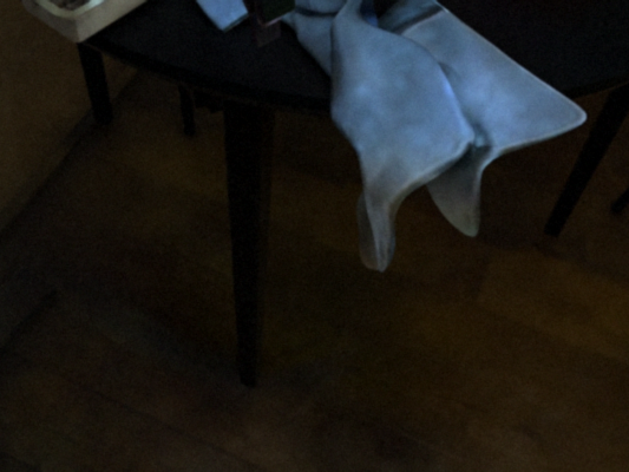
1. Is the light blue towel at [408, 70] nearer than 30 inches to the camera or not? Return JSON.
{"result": true}
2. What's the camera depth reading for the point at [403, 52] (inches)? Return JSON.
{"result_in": 25.8}
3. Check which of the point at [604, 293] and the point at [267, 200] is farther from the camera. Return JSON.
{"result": "point at [604, 293]"}
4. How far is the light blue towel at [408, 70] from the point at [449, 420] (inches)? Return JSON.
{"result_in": 31.3}
